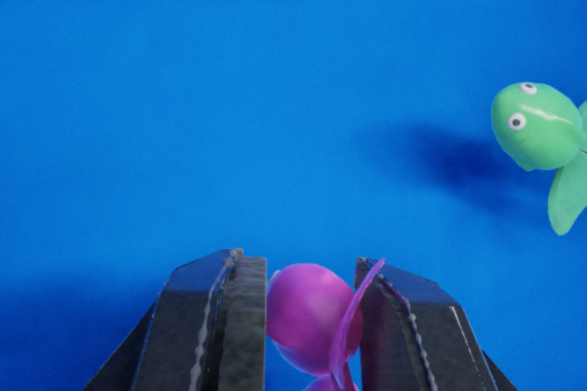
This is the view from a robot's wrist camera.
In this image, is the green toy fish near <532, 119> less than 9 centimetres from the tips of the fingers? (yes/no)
Yes
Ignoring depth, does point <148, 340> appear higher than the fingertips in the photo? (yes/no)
No
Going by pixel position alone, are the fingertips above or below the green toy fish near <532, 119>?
Below
